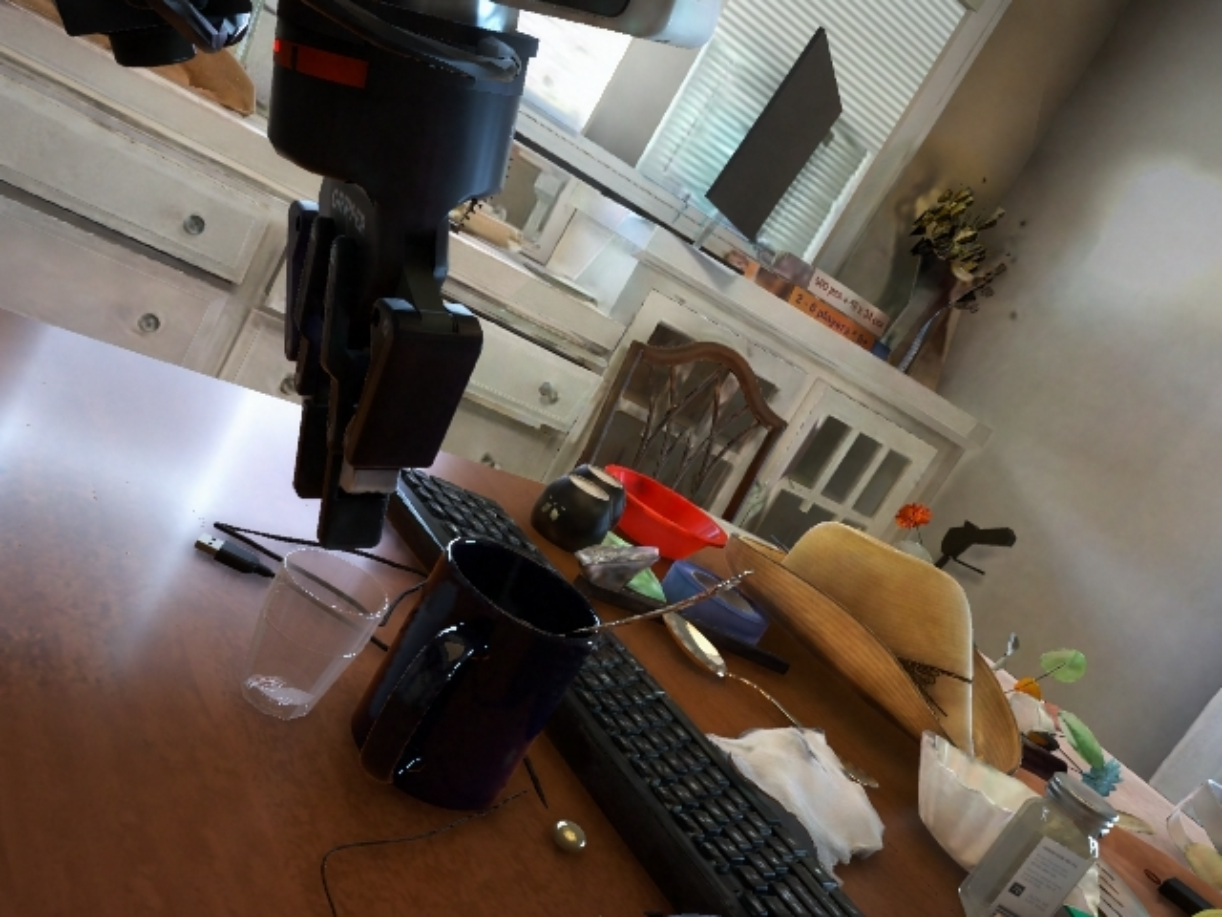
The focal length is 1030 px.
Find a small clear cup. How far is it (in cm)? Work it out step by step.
Pixel: (277, 671)
Edge pixels: (270, 714), (347, 560)
Apparent size = sqrt((347 - 270)^2 + (714 - 560)^2) = 172 px
Physical size ≈ 7.5 cm
Distance from the camera = focal length * physical size / apparent size = 1030 * 7.5 / 172 = 44.9 cm
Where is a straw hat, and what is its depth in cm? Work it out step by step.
Pixel: (898, 654)
Edge pixels: (796, 542), (1021, 739)
Apparent size = sqrt((1021 - 796)^2 + (739 - 542)^2) = 299 px
Physical size ≈ 26.6 cm
Distance from the camera = focal length * physical size / apparent size = 1030 * 26.6 / 299 = 91.6 cm
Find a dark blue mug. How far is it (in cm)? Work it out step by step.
Pixel: (434, 746)
Edge pixels: (407, 794), (540, 562)
Apparent size = sqrt((540 - 407)^2 + (794 - 562)^2) = 267 px
Physical size ≈ 12.5 cm
Distance from the camera = focal length * physical size / apparent size = 1030 * 12.5 / 267 = 48.2 cm
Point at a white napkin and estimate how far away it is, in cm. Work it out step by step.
Pixel: (766, 765)
Edge pixels: (755, 728), (870, 855)
Apparent size = sqrt((870 - 755)^2 + (855 - 728)^2) = 171 px
Physical size ≈ 10.8 cm
Distance from the camera = focal length * physical size / apparent size = 1030 * 10.8 / 171 = 65.1 cm
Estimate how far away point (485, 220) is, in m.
2.10
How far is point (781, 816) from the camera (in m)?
0.60
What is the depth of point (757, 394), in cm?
223.9
